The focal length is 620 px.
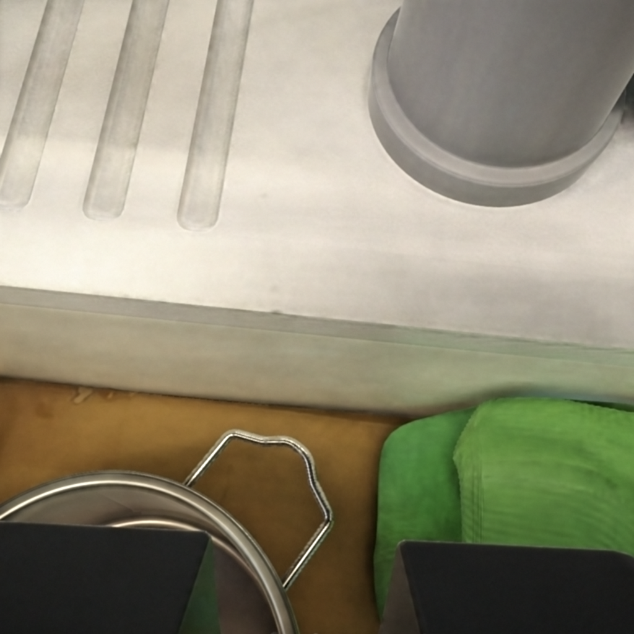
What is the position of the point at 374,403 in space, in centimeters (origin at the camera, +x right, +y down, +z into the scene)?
(1.8, 2.8, 19.9)

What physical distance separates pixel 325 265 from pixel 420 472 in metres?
0.096

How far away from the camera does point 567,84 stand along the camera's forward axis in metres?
0.094

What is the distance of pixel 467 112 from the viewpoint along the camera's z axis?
10.4cm

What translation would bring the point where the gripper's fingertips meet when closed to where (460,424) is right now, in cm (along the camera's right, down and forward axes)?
(4.8, -4.6, 4.0)

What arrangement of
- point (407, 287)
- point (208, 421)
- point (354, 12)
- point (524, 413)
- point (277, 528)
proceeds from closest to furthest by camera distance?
1. point (407, 287)
2. point (354, 12)
3. point (524, 413)
4. point (277, 528)
5. point (208, 421)

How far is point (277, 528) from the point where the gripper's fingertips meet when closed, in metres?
0.047

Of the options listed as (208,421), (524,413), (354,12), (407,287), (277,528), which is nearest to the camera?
(407,287)

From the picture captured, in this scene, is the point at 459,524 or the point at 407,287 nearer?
the point at 407,287

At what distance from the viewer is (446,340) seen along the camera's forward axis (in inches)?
4.68

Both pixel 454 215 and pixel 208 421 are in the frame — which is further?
pixel 208 421

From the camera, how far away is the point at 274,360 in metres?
0.159

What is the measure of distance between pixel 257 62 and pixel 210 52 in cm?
1.1

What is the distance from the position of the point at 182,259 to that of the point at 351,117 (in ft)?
0.149

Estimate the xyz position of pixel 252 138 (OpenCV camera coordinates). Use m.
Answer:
(-0.013, -0.036, 0.125)

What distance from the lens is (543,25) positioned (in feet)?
0.277

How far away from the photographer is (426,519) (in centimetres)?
18.2

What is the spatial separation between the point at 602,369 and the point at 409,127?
7.0 centimetres

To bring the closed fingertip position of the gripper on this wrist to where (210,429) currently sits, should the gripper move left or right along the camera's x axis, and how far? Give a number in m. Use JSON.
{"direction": "left", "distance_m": 0.030}

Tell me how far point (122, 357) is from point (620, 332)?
0.123 meters

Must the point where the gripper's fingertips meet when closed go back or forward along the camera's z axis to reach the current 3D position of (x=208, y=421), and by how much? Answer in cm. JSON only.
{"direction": "forward", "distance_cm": 6.4}

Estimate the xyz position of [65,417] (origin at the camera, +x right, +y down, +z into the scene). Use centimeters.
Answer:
(-8.4, 3.4, 20.9)

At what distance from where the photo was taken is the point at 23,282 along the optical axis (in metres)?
0.115

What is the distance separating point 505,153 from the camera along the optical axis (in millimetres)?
110

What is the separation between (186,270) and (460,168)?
0.177 feet

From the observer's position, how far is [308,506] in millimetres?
193

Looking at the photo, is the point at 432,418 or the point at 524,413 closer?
the point at 524,413
